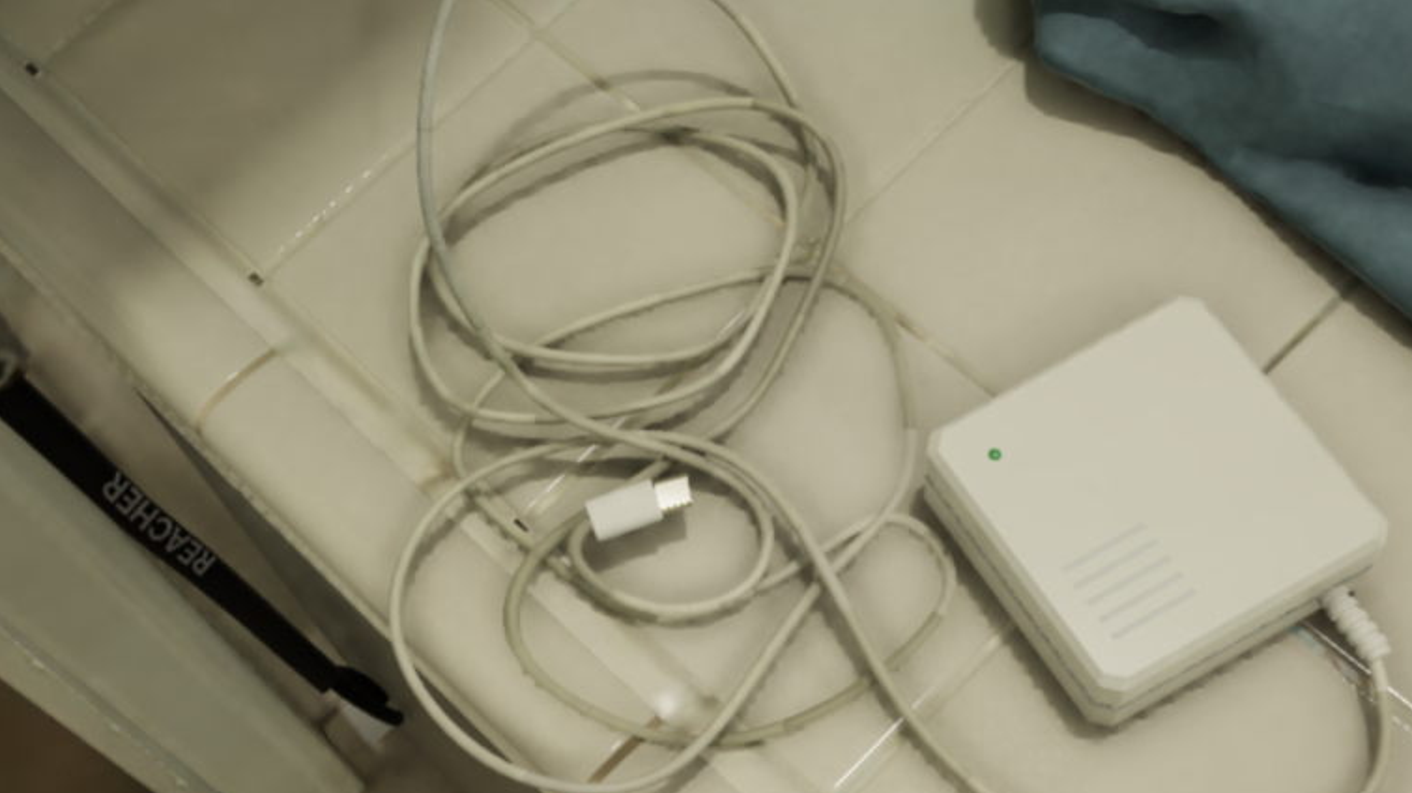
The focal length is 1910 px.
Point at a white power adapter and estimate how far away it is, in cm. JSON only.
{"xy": [1104, 537], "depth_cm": 45.0}
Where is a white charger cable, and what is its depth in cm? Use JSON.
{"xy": [616, 511], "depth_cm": 48.3}
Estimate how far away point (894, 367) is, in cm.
50.6
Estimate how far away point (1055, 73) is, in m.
0.512
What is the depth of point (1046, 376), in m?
0.465
